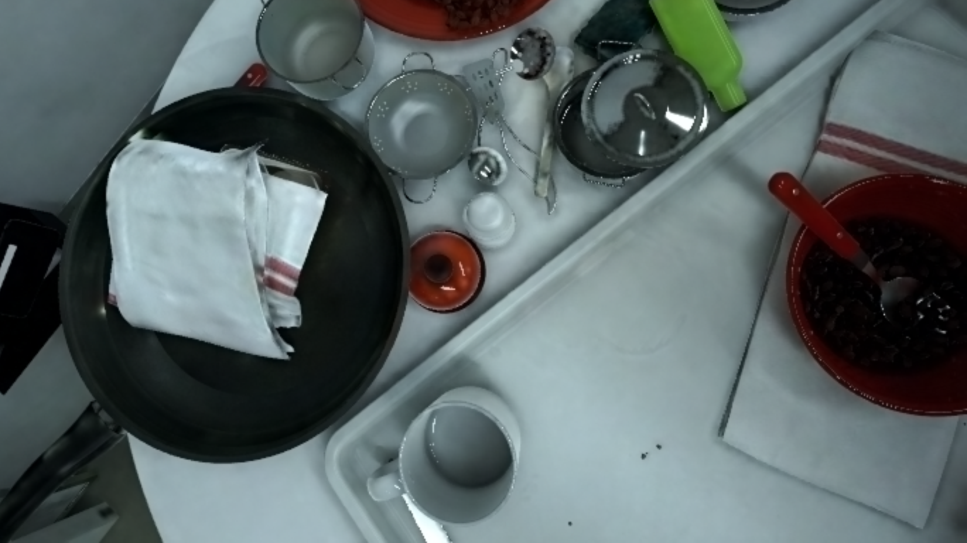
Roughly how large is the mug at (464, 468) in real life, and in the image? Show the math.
Actual size ≈ 8.1 cm
Edges: (408, 426), (507, 501)
Apparent size = sqrt((507 - 408)^2 + (501 - 426)^2) = 124 px
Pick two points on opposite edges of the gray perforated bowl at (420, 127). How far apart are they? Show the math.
Actual size ≈ 9.7 cm
Edges: (377, 91), (460, 162)
Apparent size = sqrt((460 - 377)^2 + (162 - 91)^2) = 109 px
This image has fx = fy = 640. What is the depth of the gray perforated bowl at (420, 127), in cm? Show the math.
Depth = focal length * actual size / apparent size = 640 * 9.7 / 109 = 57.0 cm
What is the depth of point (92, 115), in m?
0.755
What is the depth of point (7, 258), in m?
0.681
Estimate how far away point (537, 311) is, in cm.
53.3
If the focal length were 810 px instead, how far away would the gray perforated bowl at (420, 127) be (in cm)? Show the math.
Depth = focal length * actual size / apparent size = 810 * 9.7 / 109 = 72.1 cm
